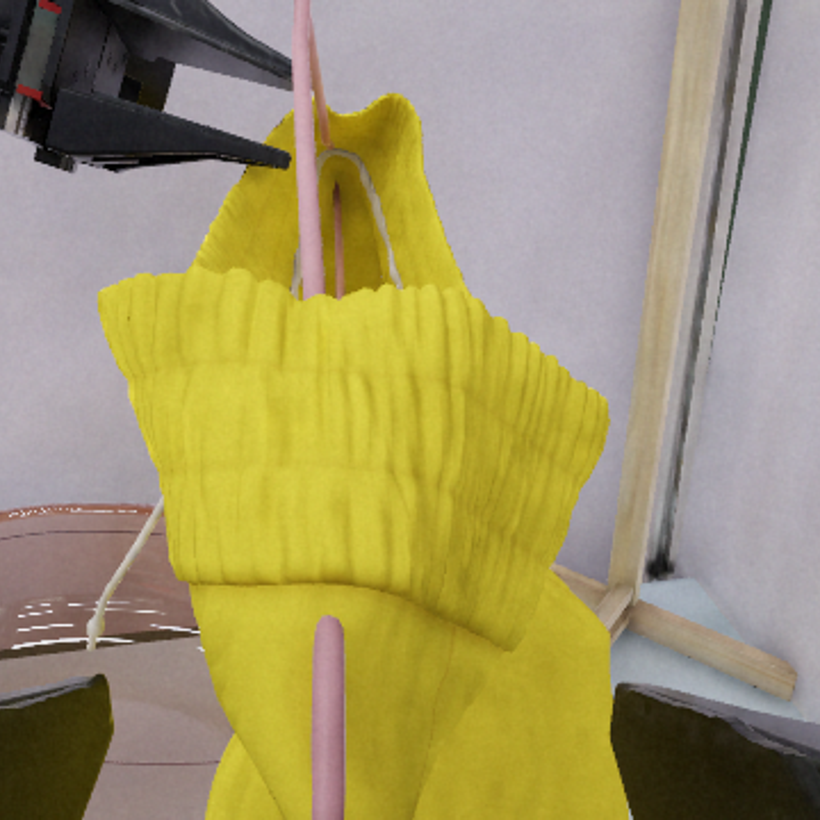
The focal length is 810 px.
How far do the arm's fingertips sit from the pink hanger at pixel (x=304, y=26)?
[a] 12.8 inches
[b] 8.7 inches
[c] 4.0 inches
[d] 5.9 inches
d
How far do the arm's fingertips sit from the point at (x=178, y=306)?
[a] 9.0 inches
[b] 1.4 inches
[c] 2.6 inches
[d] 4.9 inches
c
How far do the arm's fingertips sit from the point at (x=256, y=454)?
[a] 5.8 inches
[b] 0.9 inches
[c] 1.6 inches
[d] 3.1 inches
c
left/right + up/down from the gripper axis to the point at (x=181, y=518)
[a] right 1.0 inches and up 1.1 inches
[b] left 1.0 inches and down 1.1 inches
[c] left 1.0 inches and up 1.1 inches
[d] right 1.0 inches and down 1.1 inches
c
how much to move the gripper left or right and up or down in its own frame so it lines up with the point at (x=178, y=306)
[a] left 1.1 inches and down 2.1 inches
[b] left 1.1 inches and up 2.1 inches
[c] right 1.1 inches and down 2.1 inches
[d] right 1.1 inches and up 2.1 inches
b
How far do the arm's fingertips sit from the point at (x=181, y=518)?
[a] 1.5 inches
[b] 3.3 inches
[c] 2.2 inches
a
